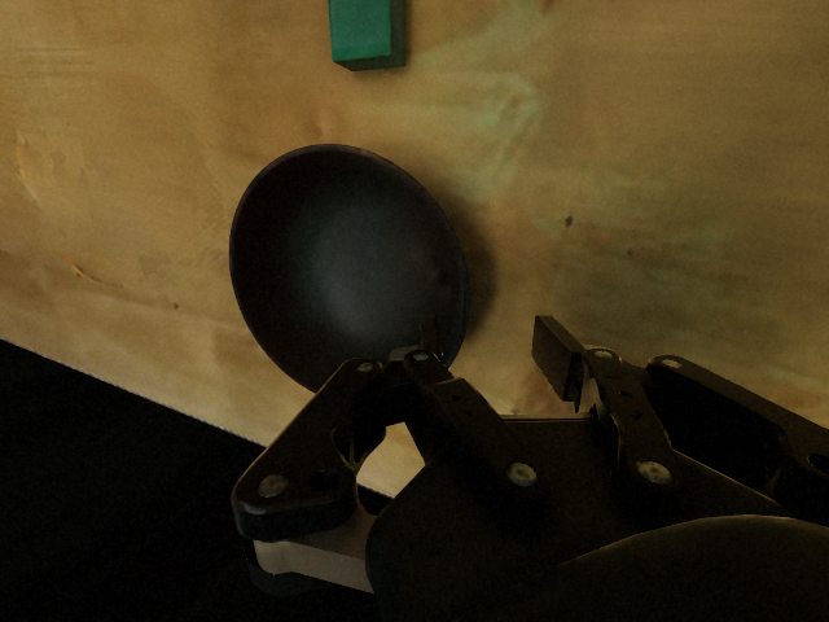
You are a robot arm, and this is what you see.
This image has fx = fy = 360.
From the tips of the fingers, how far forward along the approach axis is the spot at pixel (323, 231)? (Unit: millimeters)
Looks like 129mm.

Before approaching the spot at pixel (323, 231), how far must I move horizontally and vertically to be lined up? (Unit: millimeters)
It needs 102mm left and 27mm up.

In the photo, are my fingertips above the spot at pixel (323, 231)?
No.

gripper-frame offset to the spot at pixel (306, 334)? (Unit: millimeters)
Shift 118mm left, 52mm down and 108mm forward.

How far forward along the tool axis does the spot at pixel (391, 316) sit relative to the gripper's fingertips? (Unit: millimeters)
Looks like 114mm.

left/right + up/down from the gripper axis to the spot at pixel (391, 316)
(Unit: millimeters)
It's 49mm left and 39mm down.

